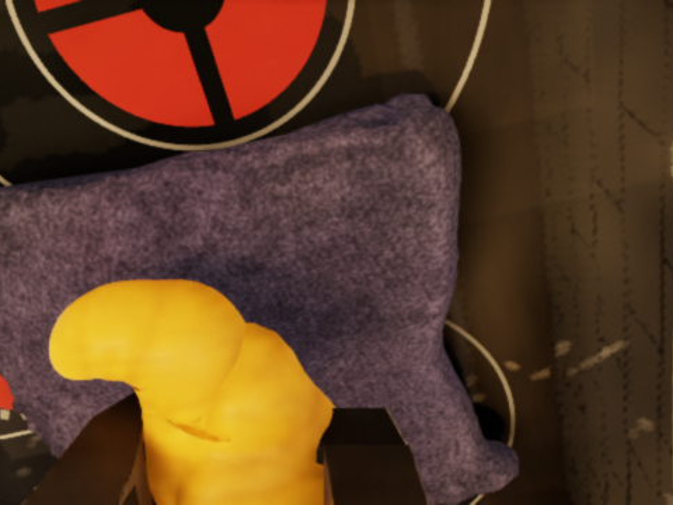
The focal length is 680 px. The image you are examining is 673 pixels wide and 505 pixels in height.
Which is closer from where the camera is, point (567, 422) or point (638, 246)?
point (638, 246)

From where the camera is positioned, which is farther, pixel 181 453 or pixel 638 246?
pixel 638 246

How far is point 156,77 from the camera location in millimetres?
121

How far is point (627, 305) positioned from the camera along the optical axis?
15.2 cm

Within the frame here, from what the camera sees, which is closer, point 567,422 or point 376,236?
point 376,236

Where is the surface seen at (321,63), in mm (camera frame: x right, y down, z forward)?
(-3, -34, 122)

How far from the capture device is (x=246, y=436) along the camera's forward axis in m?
0.100

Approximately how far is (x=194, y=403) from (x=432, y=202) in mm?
51

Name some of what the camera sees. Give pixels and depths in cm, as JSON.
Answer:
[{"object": "yellow croissant", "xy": [236, 420], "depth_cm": 9.9}]

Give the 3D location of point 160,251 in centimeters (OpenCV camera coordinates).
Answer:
(-3.2, 0.0, 12.2)

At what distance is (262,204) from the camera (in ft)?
0.385

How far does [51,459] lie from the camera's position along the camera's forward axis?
0.169 metres

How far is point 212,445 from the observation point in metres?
0.101

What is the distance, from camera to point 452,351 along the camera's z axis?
157 millimetres

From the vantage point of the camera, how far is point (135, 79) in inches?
4.78

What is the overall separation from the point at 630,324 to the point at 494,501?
6.3 centimetres

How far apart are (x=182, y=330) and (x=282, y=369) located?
1.7cm

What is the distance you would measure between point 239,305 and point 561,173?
68mm
